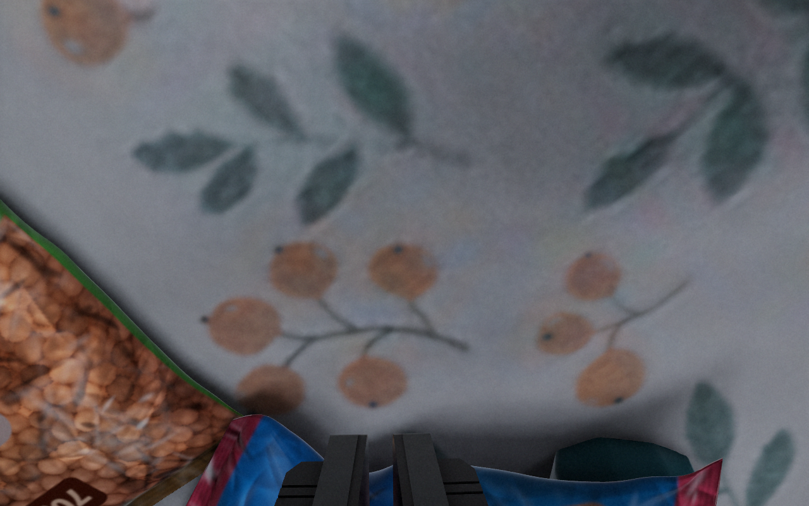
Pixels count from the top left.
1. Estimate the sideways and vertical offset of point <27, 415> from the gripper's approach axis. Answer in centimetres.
Left 9.9 centimeters, down 1.4 centimeters.
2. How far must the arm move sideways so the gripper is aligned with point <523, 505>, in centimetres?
Right 4.0 centimeters.
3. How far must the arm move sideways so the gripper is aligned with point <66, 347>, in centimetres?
Left 8.7 centimeters.
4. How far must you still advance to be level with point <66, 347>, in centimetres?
8.8 centimeters.
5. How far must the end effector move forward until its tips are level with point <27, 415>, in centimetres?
9.1 centimeters.
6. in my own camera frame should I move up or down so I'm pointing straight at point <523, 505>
Down.
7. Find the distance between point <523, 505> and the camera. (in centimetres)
23.7 centimeters.
